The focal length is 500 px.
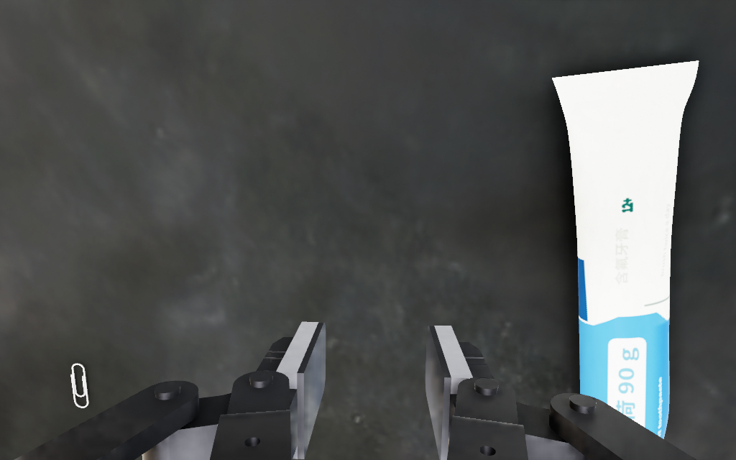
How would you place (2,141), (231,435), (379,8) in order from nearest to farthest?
(231,435)
(379,8)
(2,141)

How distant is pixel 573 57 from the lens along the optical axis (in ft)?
0.66

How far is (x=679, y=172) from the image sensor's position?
0.21 m

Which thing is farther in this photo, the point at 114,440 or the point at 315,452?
the point at 315,452

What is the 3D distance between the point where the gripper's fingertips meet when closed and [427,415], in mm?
126

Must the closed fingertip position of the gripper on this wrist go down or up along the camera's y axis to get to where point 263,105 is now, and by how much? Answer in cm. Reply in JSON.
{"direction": "up", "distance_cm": 9.1}

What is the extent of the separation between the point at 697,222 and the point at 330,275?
165 mm

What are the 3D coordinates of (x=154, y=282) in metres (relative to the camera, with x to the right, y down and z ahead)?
(-0.101, 0.025, 0.238)

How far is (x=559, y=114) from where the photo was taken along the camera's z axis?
0.686ft

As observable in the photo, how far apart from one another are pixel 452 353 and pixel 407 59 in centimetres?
12.6

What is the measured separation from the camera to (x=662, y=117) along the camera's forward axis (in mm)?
196

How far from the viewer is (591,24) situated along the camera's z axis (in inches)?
7.79

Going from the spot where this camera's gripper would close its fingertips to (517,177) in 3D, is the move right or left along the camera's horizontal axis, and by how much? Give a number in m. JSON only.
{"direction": "right", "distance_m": 0.063}

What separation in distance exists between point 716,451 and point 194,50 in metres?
0.32

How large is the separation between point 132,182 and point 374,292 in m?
0.12

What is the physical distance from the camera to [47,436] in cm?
26.8

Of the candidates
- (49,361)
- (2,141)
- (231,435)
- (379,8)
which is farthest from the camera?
(49,361)

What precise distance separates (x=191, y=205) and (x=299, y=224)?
49mm

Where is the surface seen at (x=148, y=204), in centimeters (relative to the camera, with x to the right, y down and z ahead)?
(-9.9, -1.1, 22.6)

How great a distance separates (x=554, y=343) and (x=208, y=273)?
6.64 inches

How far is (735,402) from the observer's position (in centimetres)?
25.1

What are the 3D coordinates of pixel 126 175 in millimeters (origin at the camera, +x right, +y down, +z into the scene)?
(-106, -24, 222)

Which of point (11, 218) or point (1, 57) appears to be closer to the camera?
point (1, 57)

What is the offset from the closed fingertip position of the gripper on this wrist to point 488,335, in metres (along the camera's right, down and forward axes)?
(0.056, 0.012, 0.094)

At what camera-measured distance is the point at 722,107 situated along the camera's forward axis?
20.7 cm

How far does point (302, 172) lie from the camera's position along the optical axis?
220 mm
